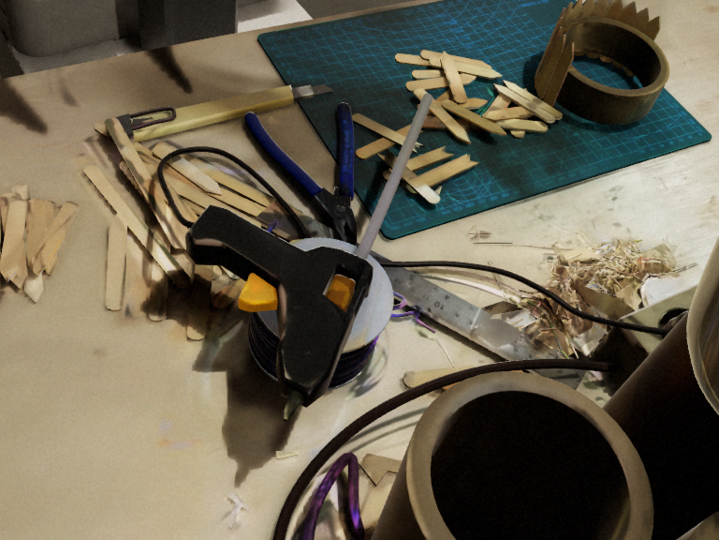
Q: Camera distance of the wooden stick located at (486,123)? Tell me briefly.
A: It's 608 millimetres away.
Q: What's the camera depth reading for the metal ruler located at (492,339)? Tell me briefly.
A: Its depth is about 499 millimetres.
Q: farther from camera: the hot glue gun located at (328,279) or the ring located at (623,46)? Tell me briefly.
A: Farther: the ring
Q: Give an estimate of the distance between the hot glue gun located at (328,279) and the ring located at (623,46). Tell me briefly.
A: It comes to 387 millimetres.
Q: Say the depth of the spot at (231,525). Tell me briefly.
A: 410 millimetres, roughly.
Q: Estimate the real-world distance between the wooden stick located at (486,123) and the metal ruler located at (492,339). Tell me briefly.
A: The distance is about 189 millimetres.
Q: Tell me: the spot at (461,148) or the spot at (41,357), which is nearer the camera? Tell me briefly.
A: That's the spot at (41,357).
